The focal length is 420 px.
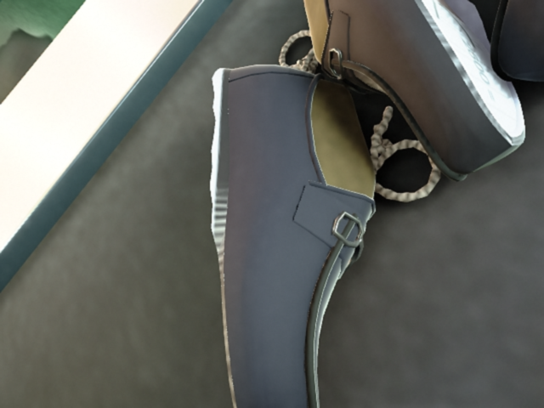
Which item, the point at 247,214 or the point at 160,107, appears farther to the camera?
the point at 160,107

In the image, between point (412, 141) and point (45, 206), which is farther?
point (45, 206)

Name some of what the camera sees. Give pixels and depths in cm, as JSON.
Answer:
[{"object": "dark shoe", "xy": [299, 190], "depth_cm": 20.8}]

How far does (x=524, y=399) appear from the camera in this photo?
183mm

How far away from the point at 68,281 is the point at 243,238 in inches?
9.66

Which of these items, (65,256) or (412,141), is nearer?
(412,141)

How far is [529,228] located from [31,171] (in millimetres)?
431

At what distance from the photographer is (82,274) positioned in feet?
1.177

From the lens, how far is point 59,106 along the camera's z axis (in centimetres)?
45.6

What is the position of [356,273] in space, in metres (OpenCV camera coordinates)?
(0.049, 0.040, 0.243)

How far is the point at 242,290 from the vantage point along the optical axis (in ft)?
0.583

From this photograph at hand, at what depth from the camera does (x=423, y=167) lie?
0.251 meters

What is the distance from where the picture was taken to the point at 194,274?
30.1 centimetres

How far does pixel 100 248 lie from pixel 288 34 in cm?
24.6

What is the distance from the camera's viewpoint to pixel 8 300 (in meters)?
0.394

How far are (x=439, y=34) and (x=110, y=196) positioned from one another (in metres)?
0.306

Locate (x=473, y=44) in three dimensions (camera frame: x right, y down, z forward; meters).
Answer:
(0.109, -0.086, 0.227)

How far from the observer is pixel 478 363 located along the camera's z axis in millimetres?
196
